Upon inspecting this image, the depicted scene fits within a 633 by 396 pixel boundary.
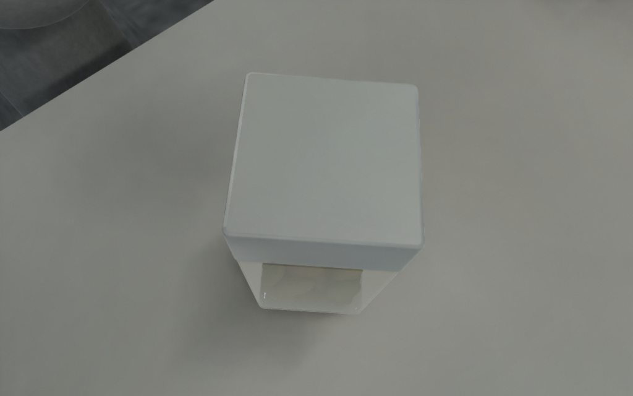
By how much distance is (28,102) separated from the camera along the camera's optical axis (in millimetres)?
529

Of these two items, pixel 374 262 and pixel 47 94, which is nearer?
pixel 374 262

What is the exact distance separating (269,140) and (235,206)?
0.02 meters

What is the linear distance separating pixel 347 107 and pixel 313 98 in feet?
0.04

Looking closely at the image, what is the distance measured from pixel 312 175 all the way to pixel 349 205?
1.4 cm

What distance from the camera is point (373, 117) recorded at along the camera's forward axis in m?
0.14

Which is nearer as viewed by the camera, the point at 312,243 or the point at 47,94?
the point at 312,243

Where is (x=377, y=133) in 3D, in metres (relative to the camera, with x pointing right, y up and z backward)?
(0.019, 0.020, -0.134)

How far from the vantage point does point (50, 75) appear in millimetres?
510

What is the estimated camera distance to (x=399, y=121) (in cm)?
13.6

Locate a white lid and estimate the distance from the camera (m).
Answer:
(331, 167), 0.129 m

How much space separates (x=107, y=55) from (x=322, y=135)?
512 mm

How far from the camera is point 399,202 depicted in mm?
125

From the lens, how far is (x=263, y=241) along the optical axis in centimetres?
12.1

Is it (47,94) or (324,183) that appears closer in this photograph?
(324,183)

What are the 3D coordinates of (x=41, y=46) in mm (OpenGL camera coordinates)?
(-314, 173, -494)

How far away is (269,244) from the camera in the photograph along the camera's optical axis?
0.12m

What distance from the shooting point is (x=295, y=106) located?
13.7 cm
